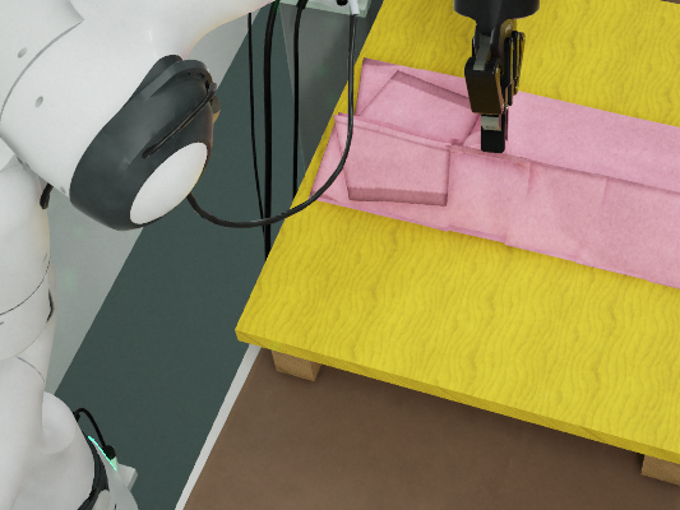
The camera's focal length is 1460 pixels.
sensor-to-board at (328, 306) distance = 1.34 metres
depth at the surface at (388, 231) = 1.38 metres
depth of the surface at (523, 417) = 1.28 metres
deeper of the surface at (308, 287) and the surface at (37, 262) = the surface at (308, 287)
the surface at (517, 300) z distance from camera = 1.33 metres
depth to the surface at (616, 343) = 1.29 metres
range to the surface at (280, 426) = 1.39 metres
